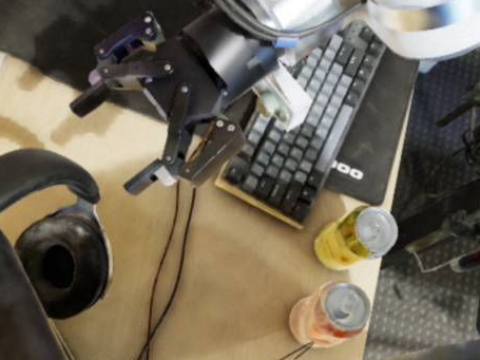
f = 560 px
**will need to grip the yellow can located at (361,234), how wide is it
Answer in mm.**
65 mm

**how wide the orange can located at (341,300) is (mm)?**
68 mm

